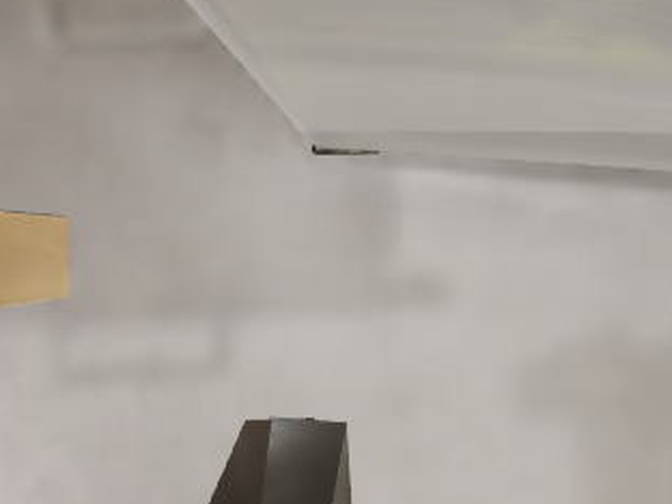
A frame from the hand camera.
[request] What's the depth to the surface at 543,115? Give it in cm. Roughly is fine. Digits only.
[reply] 69
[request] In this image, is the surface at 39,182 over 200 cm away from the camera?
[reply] nope
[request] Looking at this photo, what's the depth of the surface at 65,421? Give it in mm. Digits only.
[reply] 1073
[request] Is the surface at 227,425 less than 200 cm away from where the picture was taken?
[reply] yep
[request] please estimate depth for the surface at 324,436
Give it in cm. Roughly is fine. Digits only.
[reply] 13
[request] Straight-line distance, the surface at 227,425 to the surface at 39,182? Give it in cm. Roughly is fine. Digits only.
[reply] 21
